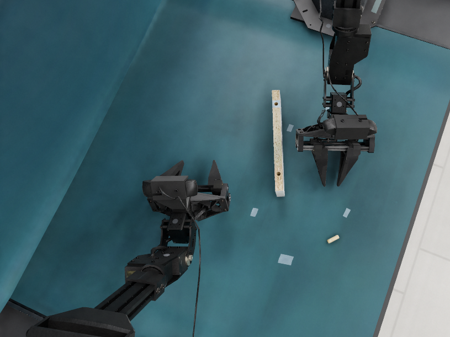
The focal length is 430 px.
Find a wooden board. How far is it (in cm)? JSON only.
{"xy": [278, 133], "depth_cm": 87.9}
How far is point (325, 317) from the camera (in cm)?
81.7
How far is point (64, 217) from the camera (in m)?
0.904
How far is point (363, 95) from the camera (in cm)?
95.5
